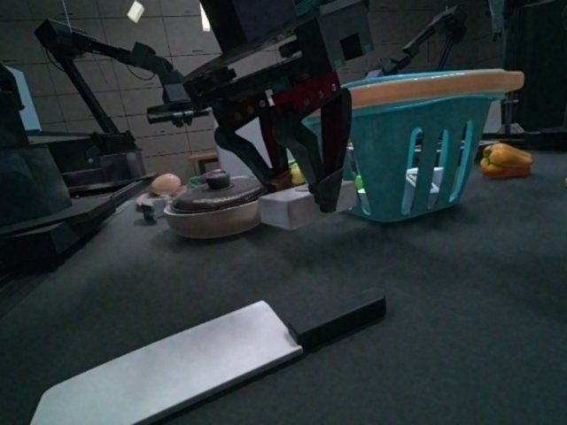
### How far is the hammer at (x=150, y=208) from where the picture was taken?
Approx. 418 mm

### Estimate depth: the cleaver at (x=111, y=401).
Approx. 125 mm

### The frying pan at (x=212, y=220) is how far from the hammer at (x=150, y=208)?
Approx. 161 mm

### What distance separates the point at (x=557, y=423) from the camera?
Approx. 91 mm

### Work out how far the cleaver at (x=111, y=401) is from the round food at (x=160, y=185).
Approx. 527 mm

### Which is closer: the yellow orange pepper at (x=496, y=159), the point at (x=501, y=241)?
The point at (x=501, y=241)

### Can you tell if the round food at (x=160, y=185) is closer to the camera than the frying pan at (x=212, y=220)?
No

